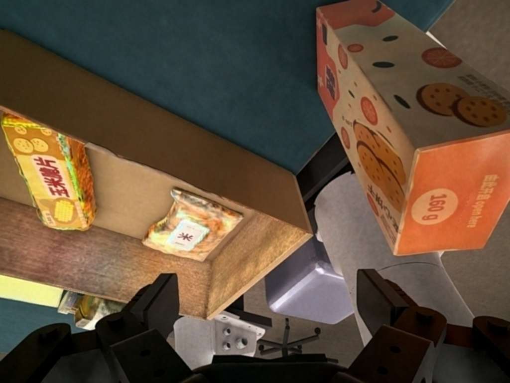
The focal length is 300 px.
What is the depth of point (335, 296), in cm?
61.8
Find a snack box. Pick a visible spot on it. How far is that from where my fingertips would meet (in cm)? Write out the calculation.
Where the fingertips would meet: at (266, 284), depth ≈ 14.9 cm
Snack box: at (432, 145), depth ≈ 11.8 cm
Ahead = object depth - fingertip depth = 11.8 - 14.9 = -3.1 cm
Right of the fingertips ≈ 6.4 cm
Down from the fingertips ≈ -6.4 cm
Distance = √(ahead² + right² + down²) = √((-3.1)² + 6.4² + (-6.4)²) = 9.6 cm
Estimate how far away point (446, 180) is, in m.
0.132
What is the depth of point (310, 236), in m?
0.345
